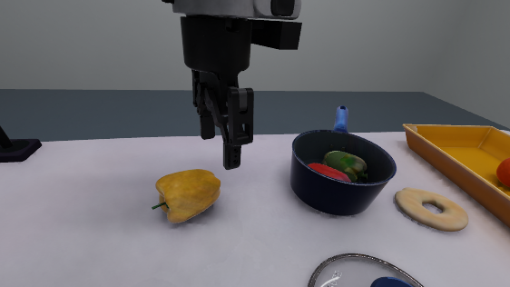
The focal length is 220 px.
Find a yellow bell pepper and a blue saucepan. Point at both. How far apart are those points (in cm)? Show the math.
Yellow bell pepper: at (193, 192), depth ≈ 32.4 cm
Blue saucepan: at (321, 192), depth ≈ 34.9 cm
Offset in the image plane ≈ 19.9 cm
Depth offset = 34.9 - 32.4 = 2.5 cm
Straight-line distance = √(offset in the image plane² + depth offset²) = √(19.9² + 2.5²) = 20.1 cm
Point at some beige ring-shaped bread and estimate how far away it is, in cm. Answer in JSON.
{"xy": [421, 214], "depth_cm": 37.0}
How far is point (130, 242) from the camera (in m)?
0.320
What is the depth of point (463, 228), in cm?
36.0
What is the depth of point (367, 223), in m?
0.369
